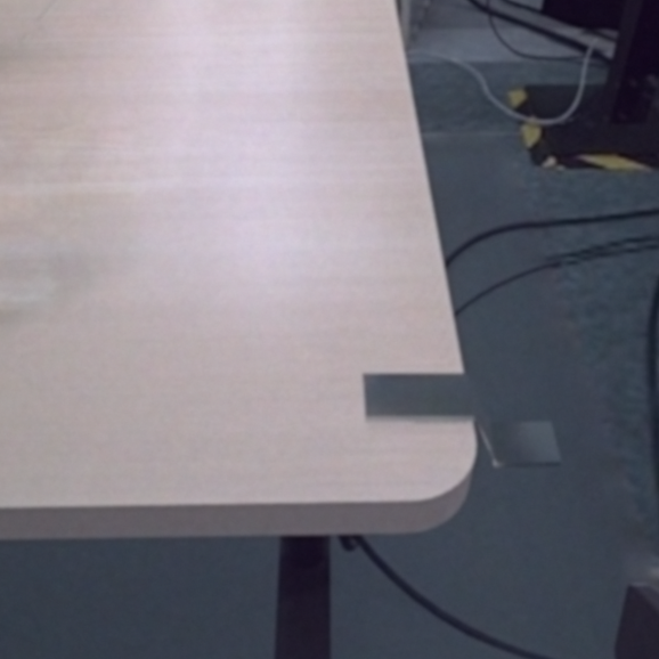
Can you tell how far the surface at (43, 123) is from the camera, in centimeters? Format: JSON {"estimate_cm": 43.5}
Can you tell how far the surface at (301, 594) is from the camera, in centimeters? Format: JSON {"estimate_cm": 83.5}
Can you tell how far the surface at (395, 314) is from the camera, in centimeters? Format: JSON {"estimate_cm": 31.6}
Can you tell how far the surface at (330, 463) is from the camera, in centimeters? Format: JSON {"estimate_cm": 26.3}
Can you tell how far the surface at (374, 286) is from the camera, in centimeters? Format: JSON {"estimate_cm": 32.8}
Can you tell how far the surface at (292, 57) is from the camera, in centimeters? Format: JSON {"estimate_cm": 49.2}
